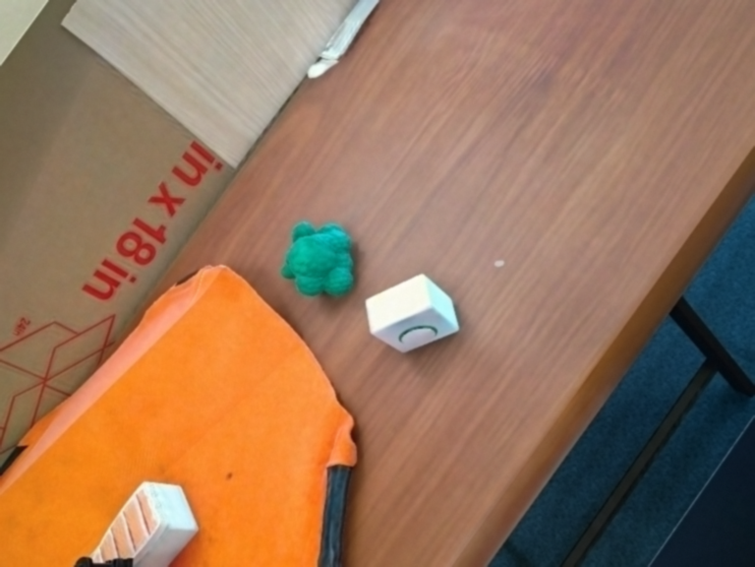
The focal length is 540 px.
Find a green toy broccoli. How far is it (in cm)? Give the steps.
Location: (321, 250)
Opposite edges: (317, 231), (317, 295)
Span in the image = 295 - 231 = 64 px
True span ≈ 4.2 cm
Distance from the camera = focal length * true span / span in the image = 540 * 4.2 / 64 = 35.4 cm
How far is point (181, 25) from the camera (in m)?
0.398
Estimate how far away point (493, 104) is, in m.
0.341
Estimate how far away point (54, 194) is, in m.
0.396
